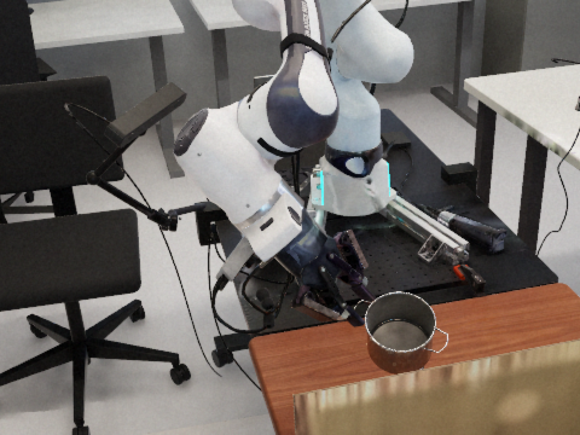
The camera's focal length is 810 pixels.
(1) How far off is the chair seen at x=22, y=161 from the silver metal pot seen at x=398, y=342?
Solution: Estimated: 1.63 m.
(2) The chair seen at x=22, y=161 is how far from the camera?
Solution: 2.42 m.
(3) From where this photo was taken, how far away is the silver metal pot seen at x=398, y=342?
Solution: 1.15 m from the camera.
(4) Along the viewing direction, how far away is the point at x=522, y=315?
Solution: The depth is 1.41 m.
